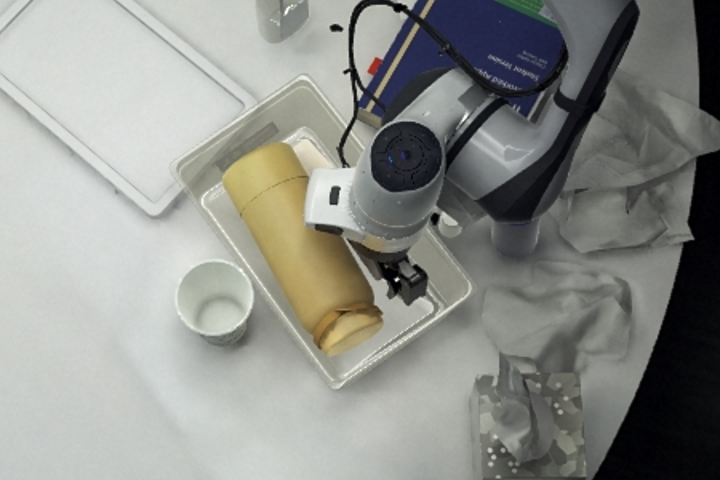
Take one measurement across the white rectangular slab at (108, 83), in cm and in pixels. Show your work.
Actual span ≈ 19.6 cm
Endpoints: (59, 141), (161, 22)
Apparent span = √((161 - 59)² + (141 - 22)²) = 157 px
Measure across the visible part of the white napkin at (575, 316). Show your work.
Actual span ≈ 16.4 cm
Endpoints: (481, 316), (630, 316)
Apparent span = 630 - 481 = 149 px
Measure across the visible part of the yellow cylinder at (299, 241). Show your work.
Actual span ≈ 20.7 cm
Endpoints: (249, 152), (337, 308)
Apparent span = √((337 - 249)² + (308 - 152)²) = 179 px
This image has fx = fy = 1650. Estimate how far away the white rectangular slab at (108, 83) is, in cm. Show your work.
Depth = focal length · actual span / apparent span = 1650 · 19.6 / 157 = 206.0 cm
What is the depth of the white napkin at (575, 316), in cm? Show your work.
Depth = focal length · actual span / apparent span = 1650 · 16.4 / 149 = 181.6 cm
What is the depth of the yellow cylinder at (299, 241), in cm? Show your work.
Depth = focal length · actual span / apparent span = 1650 · 20.7 / 179 = 190.8 cm
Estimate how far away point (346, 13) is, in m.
2.03
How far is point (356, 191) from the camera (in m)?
1.66
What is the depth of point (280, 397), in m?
1.89
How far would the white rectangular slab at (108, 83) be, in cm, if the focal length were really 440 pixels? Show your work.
Depth = focal length · actual span / apparent span = 440 · 19.6 / 157 = 54.9 cm
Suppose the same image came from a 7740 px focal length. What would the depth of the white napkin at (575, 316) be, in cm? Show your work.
Depth = focal length · actual span / apparent span = 7740 · 16.4 / 149 = 851.9 cm
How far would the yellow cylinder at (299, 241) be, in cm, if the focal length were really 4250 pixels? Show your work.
Depth = focal length · actual span / apparent span = 4250 · 20.7 / 179 = 491.5 cm
